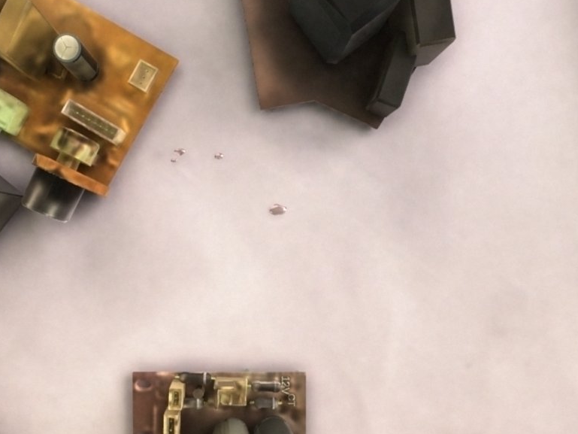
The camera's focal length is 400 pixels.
Which is the more faraway one, pixel (534, 86) or the orange circuit board seen at (67, 59)?
[A] pixel (534, 86)
[B] the orange circuit board seen at (67, 59)
-> [A] pixel (534, 86)
Which is the more faraway one, pixel (13, 44) or pixel (62, 18)?
[A] pixel (13, 44)
[B] pixel (62, 18)
-> [B] pixel (62, 18)
What's the range from the camera to pixel (439, 376)?
[A] 18.6 cm
[B] 32.9 cm
[C] 10.6 cm
[D] 57.9 cm
-> [A] 18.6 cm
How far from the camera would you say pixel (502, 4) is?
[A] 12.7 cm
[B] 20.0 cm
-> [B] 20.0 cm
What's the camera's distance to pixel (518, 199)?
[A] 19.6 cm
[B] 10.1 cm
-> [A] 19.6 cm
